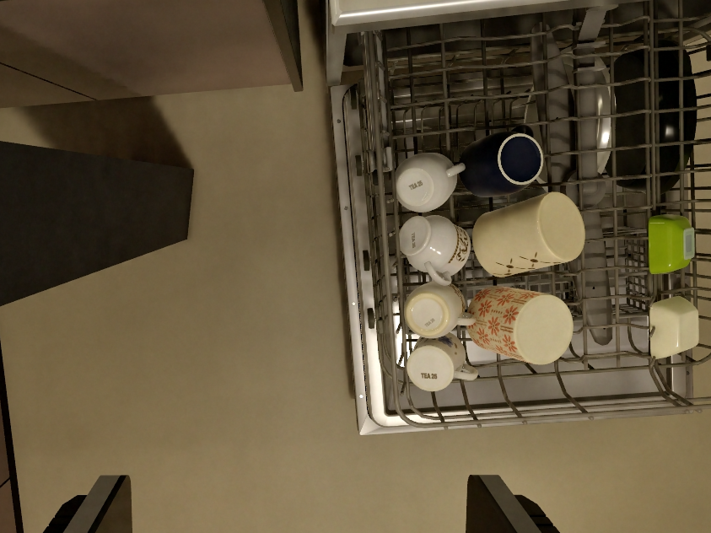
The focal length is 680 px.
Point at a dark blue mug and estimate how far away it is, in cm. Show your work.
Position in the image: (518, 158)
Opposite edges: (459, 178), (541, 150)
Size in the image = √((541 - 459)² + (178 - 150)²) = 87 px
Actual size ≈ 9.6 cm
Distance from the camera = focal length × actual size / size in the image = 680 × 9.6 / 87 = 75.0 cm
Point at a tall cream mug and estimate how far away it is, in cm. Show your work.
Position in the image: (523, 224)
Opposite edges: (475, 254), (581, 219)
Size in the image = √((581 - 475)² + (254 - 219)²) = 112 px
Actual size ≈ 12.0 cm
Distance from the camera = focal length × actual size / size in the image = 680 × 12.0 / 112 = 72.9 cm
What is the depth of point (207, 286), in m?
1.376
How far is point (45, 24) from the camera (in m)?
0.724
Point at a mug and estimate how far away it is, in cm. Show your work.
Position in the image: (506, 316)
Opposite edges: (467, 310), (571, 336)
Size in the image = √((571 - 467)² + (336 - 310)²) = 107 px
Actual size ≈ 12.0 cm
Distance from the camera = focal length × actual size / size in the image = 680 × 12.0 / 107 = 76.3 cm
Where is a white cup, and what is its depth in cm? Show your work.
Position in the image: (442, 306)
Opposite edges: (426, 283), (446, 334)
Size in the image = √((446 - 426)² + (334 - 283)²) = 55 px
Actual size ≈ 6.3 cm
Distance from the camera = focal length × actual size / size in the image = 680 × 6.3 / 55 = 77.9 cm
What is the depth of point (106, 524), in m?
0.149
